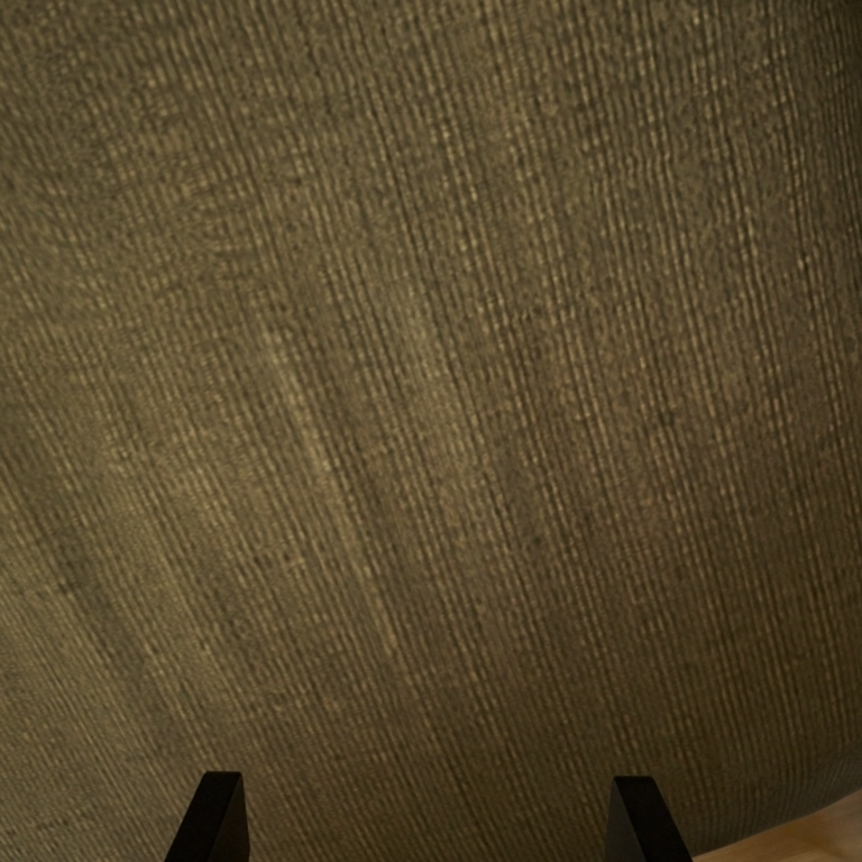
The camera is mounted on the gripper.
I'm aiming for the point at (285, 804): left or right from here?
Left.
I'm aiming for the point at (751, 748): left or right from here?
Right.
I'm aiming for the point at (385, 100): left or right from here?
Left.
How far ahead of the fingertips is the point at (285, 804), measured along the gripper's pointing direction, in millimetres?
105 mm.
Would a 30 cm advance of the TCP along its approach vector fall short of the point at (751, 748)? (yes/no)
No.
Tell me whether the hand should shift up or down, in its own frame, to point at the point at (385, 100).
Up.
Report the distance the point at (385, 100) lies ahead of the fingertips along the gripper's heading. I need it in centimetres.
10.7 cm.
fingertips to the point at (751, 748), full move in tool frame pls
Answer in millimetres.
140 mm right; 96 mm down; 107 mm forward.
